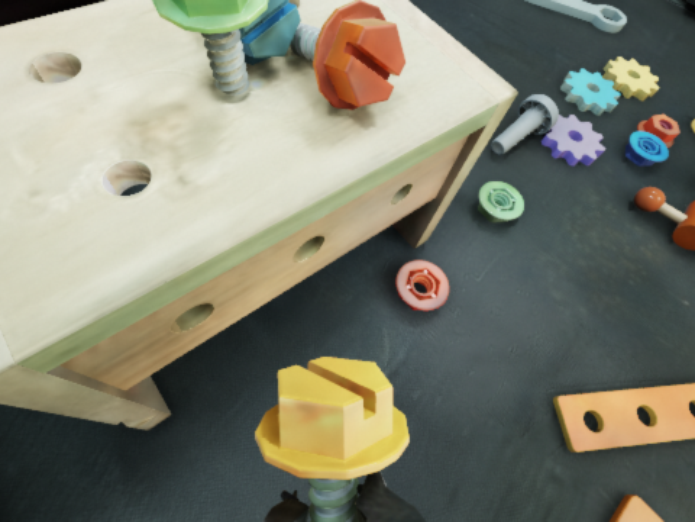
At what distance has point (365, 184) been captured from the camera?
0.138 metres

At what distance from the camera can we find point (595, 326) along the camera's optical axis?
261mm

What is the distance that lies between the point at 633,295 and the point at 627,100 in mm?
222

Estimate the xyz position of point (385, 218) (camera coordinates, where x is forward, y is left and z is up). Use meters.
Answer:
(0.195, -0.019, 0.022)

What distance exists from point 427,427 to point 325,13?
0.216 m

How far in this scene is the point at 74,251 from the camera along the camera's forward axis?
106 mm

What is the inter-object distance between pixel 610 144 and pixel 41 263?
416mm

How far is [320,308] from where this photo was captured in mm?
243

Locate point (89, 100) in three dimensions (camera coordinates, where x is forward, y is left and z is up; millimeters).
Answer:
(132, 88, 54)

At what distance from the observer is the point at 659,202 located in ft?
0.982

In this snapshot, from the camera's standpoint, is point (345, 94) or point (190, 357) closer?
point (345, 94)

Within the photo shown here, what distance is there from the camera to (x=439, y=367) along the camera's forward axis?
0.771 ft

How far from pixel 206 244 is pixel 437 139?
93 millimetres

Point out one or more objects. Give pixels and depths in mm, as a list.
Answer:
- purple gear [576,142]: 330 mm
- yellow screw [355,413]: 75 mm
- peg [545,115]: 321 mm
- clamp [694,226]: 286 mm

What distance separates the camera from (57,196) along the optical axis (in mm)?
113

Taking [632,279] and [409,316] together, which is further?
[632,279]

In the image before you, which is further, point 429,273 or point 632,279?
point 632,279

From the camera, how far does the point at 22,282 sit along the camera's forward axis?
0.101m
